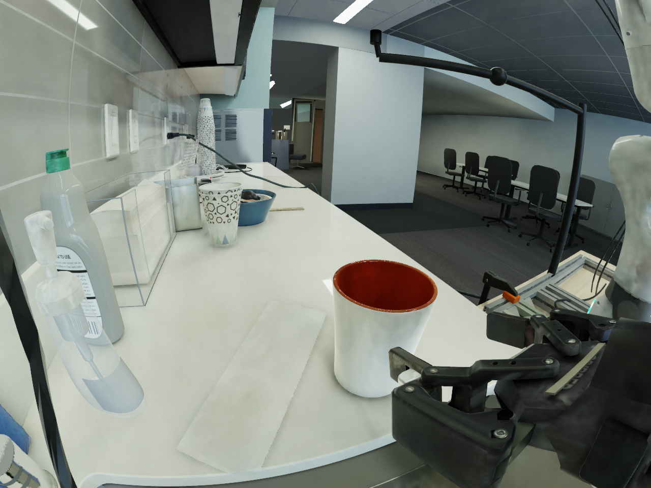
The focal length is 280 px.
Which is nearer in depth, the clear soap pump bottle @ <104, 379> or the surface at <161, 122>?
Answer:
clear soap pump bottle @ <104, 379>
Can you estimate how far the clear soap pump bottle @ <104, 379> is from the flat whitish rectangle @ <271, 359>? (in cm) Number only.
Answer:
16.9
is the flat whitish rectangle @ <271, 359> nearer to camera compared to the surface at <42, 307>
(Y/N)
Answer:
N
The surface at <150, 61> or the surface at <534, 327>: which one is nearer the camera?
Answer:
surface at <534, 327>
